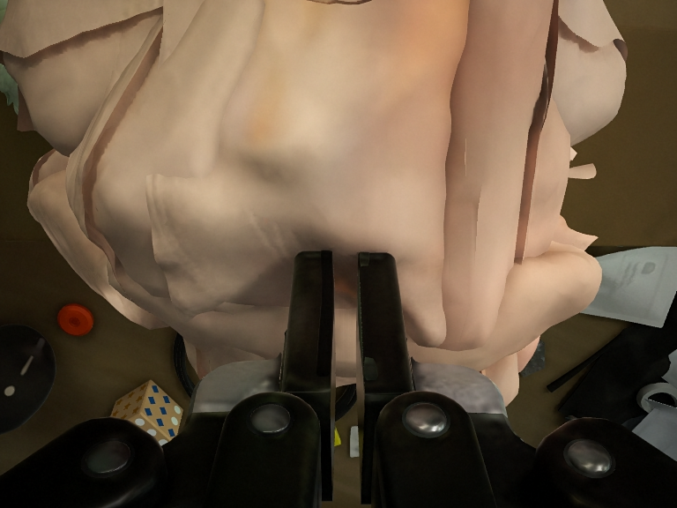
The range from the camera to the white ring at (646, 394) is 834 mm.
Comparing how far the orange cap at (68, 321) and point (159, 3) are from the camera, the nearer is point (159, 3).
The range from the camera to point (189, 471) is 92 mm.
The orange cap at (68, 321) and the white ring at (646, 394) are 630 mm apart.
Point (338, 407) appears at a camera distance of 879 mm.
